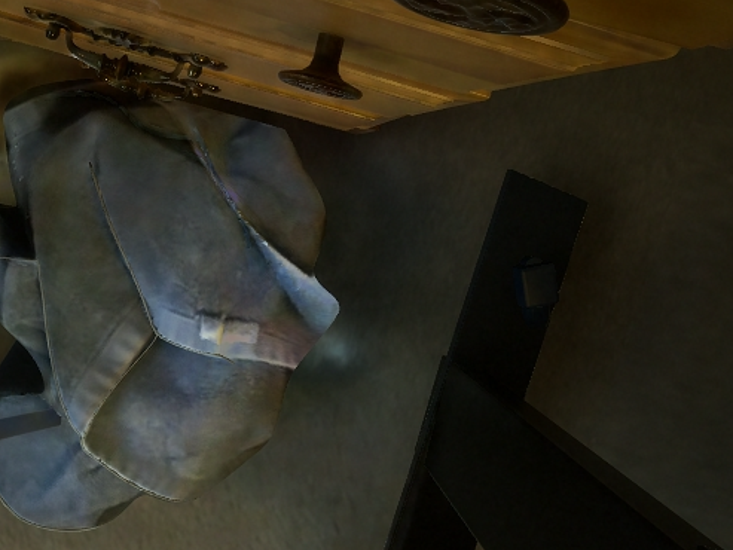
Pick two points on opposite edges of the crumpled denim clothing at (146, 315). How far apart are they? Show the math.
Real size ≈ 36.2 cm
Edge pixels: (95, 80), (187, 500)
Apparent size = √((187 − 95)² + (500 − 80)²) = 430 px
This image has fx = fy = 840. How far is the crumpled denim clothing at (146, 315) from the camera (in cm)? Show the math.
Distance = focal length × real size / apparent size = 840 × 36.2 / 430 = 70.7 cm
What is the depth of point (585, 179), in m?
0.85
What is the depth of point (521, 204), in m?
0.77
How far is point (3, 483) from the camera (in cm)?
70.9
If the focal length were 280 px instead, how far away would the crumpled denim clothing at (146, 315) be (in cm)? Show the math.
Distance = focal length × real size / apparent size = 280 × 36.2 / 430 = 23.6 cm
